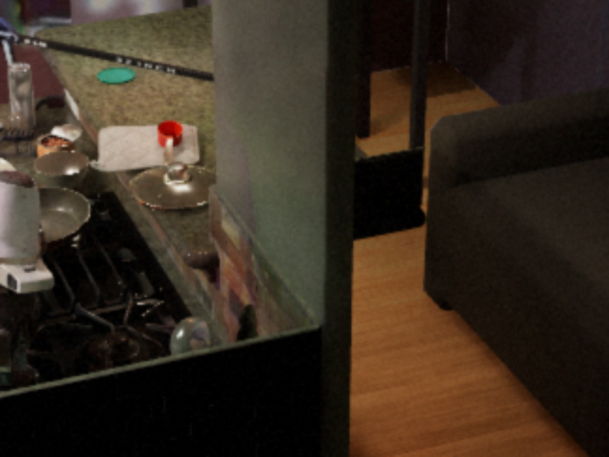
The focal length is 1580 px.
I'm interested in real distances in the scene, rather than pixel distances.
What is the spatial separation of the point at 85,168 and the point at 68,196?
0.730 ft

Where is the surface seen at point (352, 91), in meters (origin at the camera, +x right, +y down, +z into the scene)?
(0.066, -0.190, 2.184)

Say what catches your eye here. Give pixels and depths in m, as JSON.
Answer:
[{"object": "glass lid", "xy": [168, 196], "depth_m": 3.071}]

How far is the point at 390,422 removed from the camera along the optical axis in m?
4.294

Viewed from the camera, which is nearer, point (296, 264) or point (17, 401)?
point (17, 401)

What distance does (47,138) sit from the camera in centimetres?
362.4

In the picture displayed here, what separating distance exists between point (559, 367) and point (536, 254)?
31.2 cm

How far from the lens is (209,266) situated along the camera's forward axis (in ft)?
9.574

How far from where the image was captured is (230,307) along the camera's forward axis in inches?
114.28

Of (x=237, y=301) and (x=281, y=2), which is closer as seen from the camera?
(x=281, y=2)

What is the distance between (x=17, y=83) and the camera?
146.19 inches

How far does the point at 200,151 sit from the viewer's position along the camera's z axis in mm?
3295

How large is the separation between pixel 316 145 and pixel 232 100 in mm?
391

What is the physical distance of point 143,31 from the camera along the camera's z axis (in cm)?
389.3

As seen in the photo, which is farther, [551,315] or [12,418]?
[551,315]

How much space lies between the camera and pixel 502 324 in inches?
171.00

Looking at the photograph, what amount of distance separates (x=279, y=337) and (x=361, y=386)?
2.015 m

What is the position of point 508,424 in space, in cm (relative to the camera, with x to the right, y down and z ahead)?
(55.1, 52.9, 429.0)
